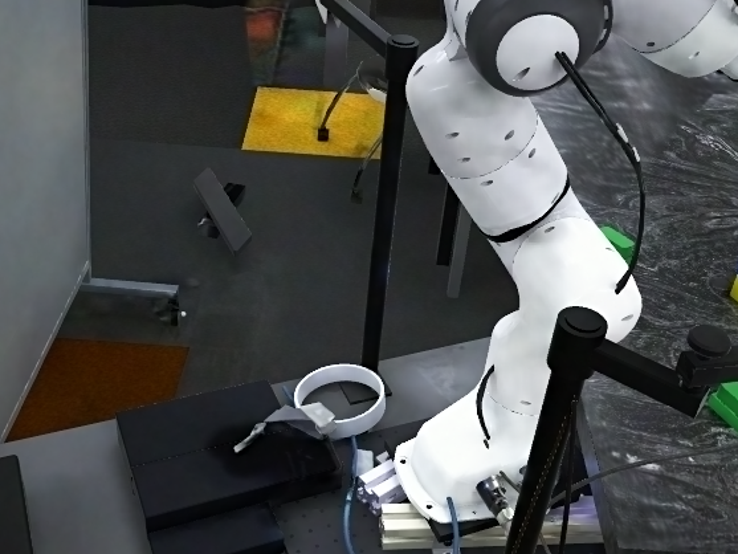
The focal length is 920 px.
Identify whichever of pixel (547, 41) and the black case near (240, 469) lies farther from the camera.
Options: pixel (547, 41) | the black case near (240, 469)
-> the black case near (240, 469)
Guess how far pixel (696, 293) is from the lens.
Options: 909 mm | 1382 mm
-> 1382 mm
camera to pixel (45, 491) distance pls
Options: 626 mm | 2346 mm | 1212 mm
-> 1212 mm
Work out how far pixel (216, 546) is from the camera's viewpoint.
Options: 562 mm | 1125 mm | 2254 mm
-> 1125 mm
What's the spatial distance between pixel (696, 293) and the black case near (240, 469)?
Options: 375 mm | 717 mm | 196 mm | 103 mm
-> 717 mm
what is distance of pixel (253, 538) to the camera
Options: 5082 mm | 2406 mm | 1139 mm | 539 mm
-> 1139 mm
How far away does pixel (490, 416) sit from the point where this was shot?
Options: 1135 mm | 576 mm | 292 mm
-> 1135 mm
